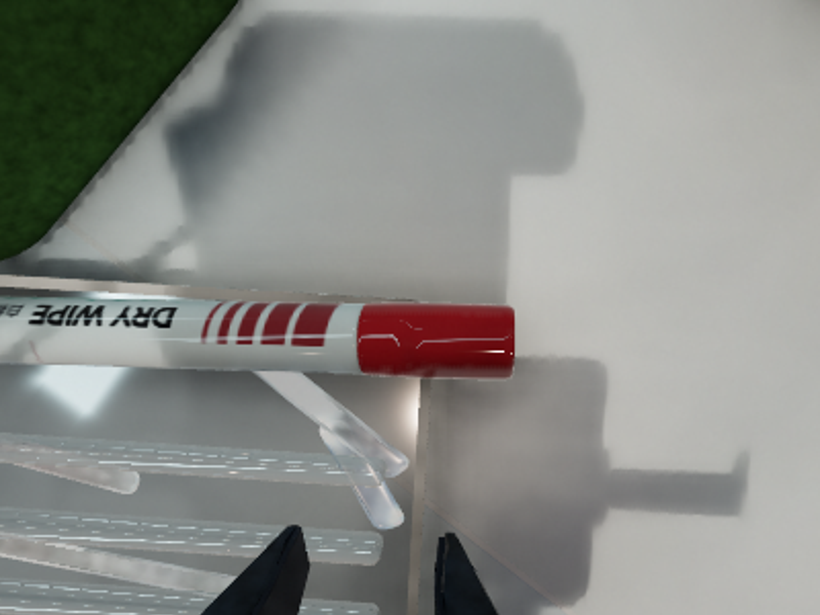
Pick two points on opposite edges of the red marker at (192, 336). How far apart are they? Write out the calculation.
Physical span ≈ 1.4 cm
Edges: (192, 368), (193, 299)
Span in pixels = √((193 - 192)² + (368 - 299)²) = 69 px
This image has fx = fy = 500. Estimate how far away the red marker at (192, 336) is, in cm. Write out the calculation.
Distance = focal length × physical span / span in pixels = 500 × 1.4 / 69 = 10.1 cm
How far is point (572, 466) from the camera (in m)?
0.128
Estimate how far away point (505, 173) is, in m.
0.118
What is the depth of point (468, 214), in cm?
12.0
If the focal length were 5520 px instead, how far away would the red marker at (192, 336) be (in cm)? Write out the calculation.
Distance = focal length × physical span / span in pixels = 5520 × 1.4 / 69 = 112.0 cm
